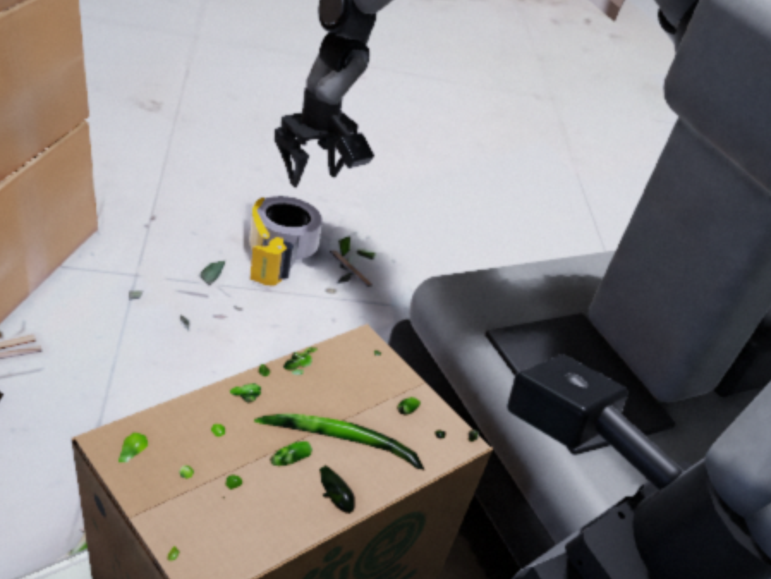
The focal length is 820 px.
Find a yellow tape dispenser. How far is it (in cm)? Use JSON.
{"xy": [287, 229], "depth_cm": 128.0}
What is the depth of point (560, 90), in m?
1.959
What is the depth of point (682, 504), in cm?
34.4
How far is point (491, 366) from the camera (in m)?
0.961
